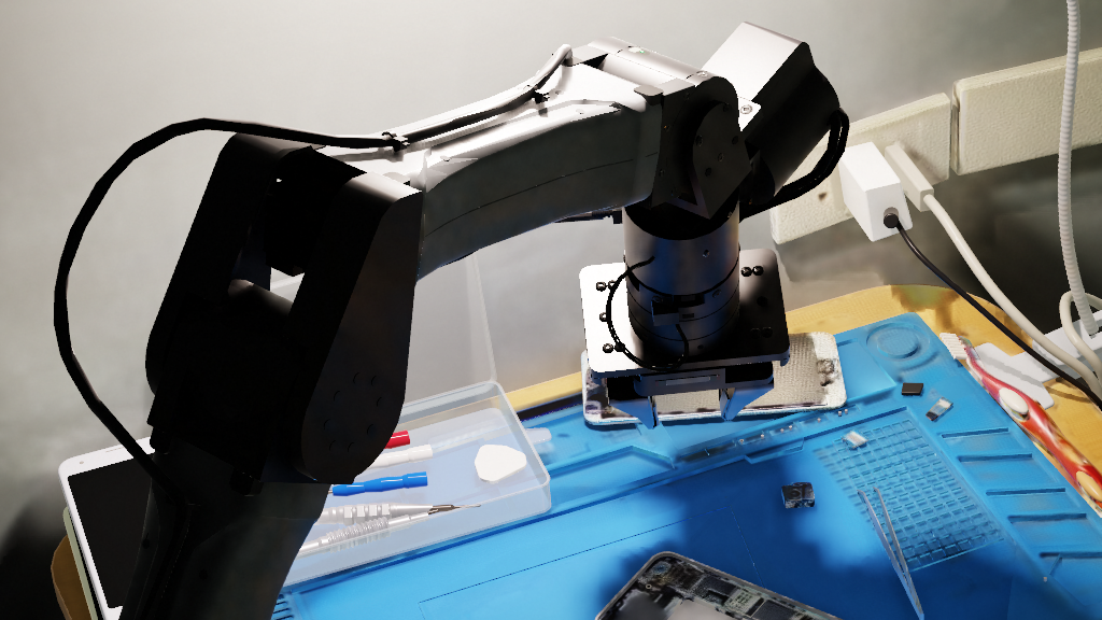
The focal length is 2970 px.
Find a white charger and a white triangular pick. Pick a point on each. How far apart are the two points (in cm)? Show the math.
White charger: at (862, 182), depth ≈ 171.8 cm
White triangular pick: at (506, 459), depth ≈ 169.3 cm
Difference in the image plane ≈ 26.0 cm
Depth difference = 171.8 − 169.3 = 2.5 cm
Total distance = √(difference in the image plane² + depth difference²) = √(26.0² + 2.5²) = 26.1 cm
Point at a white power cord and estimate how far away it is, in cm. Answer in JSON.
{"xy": [988, 282], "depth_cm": 170.2}
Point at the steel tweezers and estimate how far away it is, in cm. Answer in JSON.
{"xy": [908, 590], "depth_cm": 158.4}
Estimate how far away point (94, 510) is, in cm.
163.5
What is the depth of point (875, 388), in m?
1.735
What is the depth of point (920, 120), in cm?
175.1
